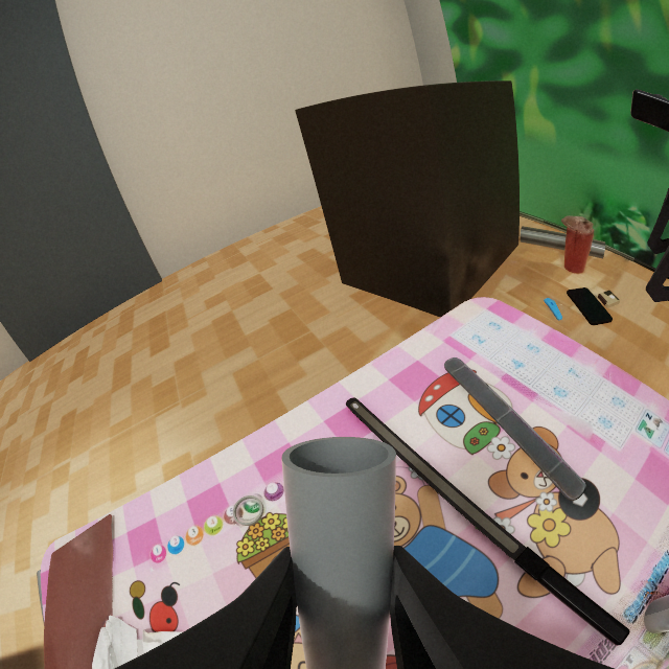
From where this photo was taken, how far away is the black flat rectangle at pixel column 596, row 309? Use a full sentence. The black flat rectangle at pixel column 596, row 309 has a depth from the camera of 71.2 centimetres.
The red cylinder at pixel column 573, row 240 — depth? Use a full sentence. From the viewpoint of this photo, the red cylinder at pixel column 573, row 240 is 78.6 centimetres away.
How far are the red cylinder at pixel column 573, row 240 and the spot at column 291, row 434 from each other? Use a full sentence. The distance of the red cylinder at pixel column 573, row 240 from the spot at column 291, row 434 is about 92.7 centimetres.
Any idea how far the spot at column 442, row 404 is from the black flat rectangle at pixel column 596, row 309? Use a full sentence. The distance from the spot at column 442, row 404 to the black flat rectangle at pixel column 596, row 309 is 72.4 centimetres.
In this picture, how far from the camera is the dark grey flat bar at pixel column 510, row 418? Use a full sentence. The image puts the dark grey flat bar at pixel column 510, row 418 at a depth of 25.7 centimetres.
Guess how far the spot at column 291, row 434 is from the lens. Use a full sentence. From the viewpoint of this photo, the spot at column 291, row 434 is 30.8 centimetres away.
